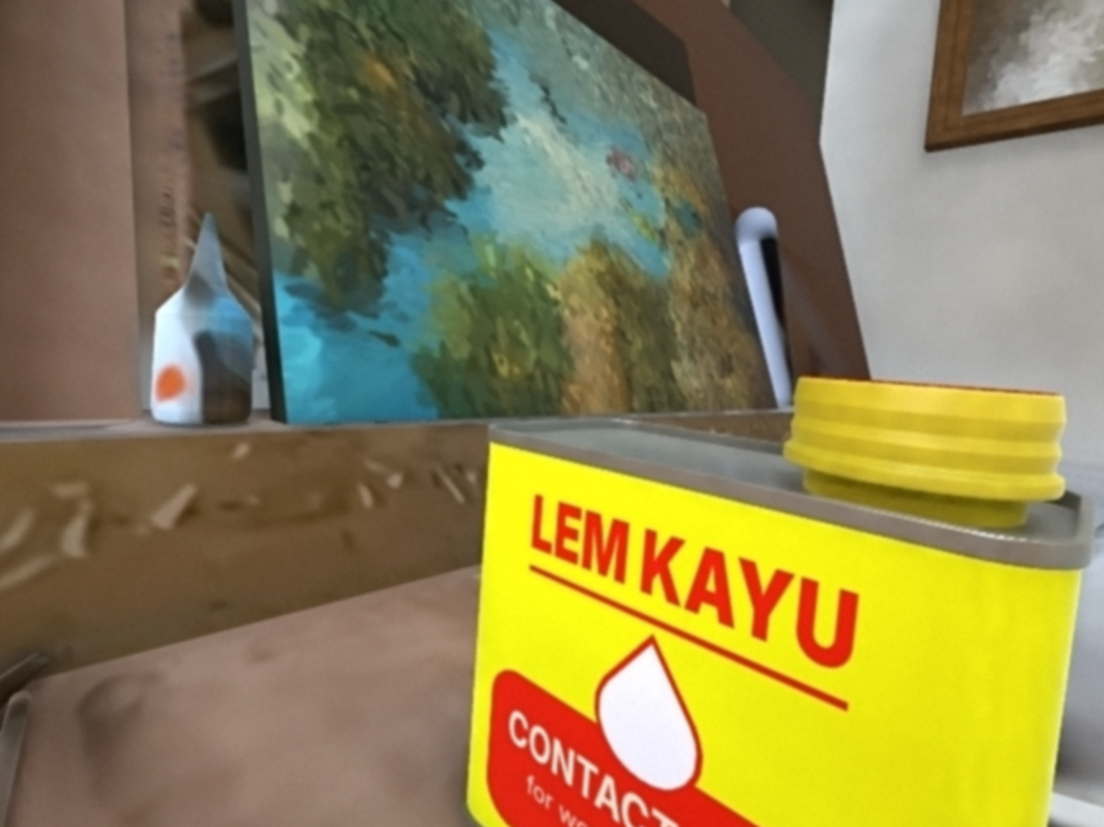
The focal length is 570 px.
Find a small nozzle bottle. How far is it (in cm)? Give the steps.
Pixel: (195, 384)
Edges: (201, 278), (201, 424)
Apparent span = 424 − 278 = 146 px
True span ≈ 6.5 cm
Distance from the camera = focal length × true span ÷ apparent span = 570 × 6.5 ÷ 146 = 25.4 cm
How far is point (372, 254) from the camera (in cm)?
33.3
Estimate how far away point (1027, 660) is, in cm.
7.0
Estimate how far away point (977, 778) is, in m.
0.072
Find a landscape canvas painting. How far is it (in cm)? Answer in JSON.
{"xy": [469, 169], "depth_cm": 41.4}
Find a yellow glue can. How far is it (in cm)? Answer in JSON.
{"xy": [793, 680], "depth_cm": 8.7}
